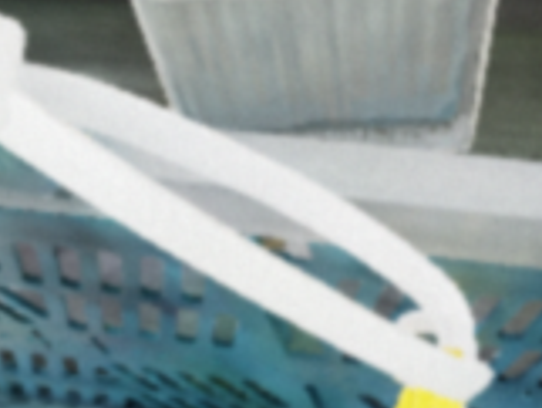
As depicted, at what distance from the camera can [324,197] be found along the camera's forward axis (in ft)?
0.276

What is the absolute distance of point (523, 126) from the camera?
1.062 feet

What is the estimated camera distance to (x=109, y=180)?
68 millimetres

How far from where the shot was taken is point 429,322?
0.091 meters

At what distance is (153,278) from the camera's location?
32.1 centimetres

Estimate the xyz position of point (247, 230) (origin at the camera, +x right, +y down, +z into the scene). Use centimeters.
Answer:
(-0.3, 0.5, 16.5)

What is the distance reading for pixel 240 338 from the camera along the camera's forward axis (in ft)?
0.701

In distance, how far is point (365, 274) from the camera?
171 millimetres

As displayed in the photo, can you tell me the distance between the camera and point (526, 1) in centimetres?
35.0

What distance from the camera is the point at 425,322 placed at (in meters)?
0.091
